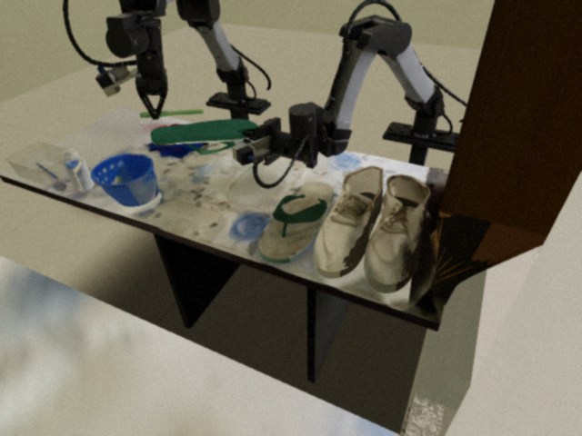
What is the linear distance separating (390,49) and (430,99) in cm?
24.5

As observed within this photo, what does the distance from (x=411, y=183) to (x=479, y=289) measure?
0.28 m

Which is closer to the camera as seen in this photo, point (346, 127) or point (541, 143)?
point (541, 143)

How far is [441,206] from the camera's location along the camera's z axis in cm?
53.3

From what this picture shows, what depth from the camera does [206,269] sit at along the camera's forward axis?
1195mm

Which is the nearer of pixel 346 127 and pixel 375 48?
pixel 375 48

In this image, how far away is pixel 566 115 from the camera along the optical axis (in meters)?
0.41

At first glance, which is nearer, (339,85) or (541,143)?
(541,143)

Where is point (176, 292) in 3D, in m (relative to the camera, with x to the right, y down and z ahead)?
(-0.313, 0.206, 1.093)

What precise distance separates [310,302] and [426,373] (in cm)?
27.1

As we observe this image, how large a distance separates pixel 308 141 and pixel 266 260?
0.27 metres

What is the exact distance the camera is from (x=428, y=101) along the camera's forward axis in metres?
1.02

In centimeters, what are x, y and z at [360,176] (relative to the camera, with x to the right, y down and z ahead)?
(15.3, -9.1, 87.9)

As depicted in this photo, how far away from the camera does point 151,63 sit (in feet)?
2.79

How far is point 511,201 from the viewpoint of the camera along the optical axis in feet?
1.60

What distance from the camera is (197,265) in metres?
1.14

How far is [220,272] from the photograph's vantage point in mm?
1278
